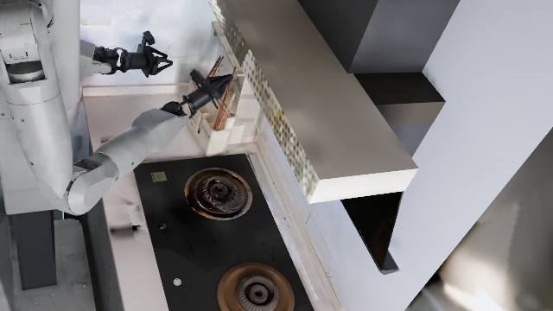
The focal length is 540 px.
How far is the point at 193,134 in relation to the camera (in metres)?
1.96

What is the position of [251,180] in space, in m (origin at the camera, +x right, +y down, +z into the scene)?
(-0.088, 0.088, 1.872)

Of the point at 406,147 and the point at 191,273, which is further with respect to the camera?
the point at 191,273

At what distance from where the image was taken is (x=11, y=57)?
3.643 feet

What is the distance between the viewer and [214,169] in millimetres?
1859

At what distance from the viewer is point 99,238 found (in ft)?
6.90

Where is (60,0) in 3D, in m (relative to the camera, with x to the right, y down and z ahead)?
(-0.493, -0.355, 1.241)

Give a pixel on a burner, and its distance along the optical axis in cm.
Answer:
(274, 288), 156.0 cm

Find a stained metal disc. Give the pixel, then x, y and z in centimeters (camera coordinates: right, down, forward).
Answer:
(196,181), at (-26.6, 8.8, 180.9)

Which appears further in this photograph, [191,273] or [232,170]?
[232,170]

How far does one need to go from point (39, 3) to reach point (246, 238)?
0.89 m

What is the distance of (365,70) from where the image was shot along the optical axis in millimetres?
1127

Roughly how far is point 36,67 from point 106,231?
857mm

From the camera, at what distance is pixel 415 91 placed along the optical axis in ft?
3.72

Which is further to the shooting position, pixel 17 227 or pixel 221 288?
pixel 17 227

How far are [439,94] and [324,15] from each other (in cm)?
29.8

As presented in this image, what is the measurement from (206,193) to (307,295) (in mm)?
453

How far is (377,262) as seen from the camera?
123.2cm

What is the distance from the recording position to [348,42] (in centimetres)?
110.2
